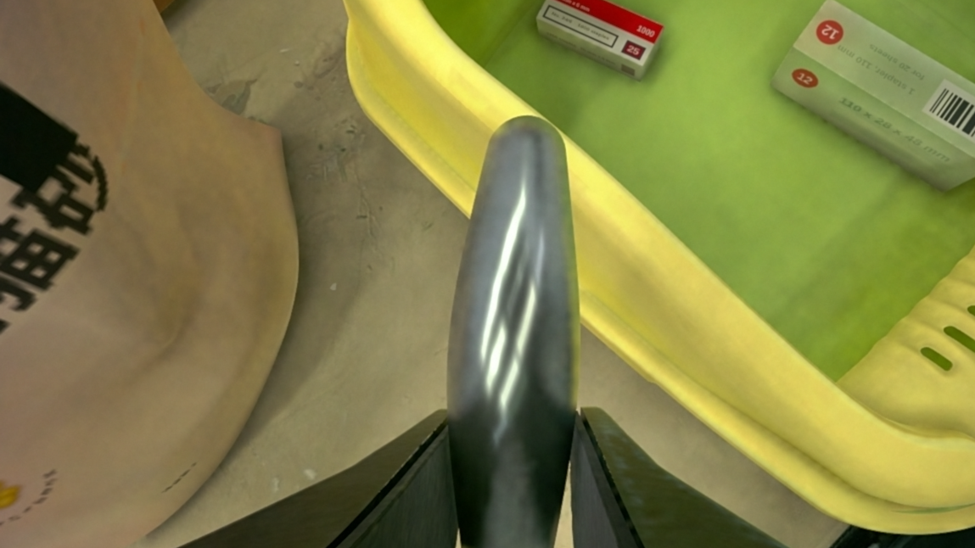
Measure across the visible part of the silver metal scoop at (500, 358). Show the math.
Physical size ≈ 1.9 cm
Opposite edges: (447, 358), (580, 358)
Apparent size = 580 − 447 = 133 px
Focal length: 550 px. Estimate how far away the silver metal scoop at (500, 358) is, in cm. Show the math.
Distance = focal length × physical size / apparent size = 550 × 1.9 / 133 = 7.9 cm
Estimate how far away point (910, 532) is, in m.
0.21
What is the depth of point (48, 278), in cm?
17.2
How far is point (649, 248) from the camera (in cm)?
17.2
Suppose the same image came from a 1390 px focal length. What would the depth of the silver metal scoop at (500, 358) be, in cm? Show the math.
Distance = focal length × physical size / apparent size = 1390 × 1.9 / 133 = 19.9 cm
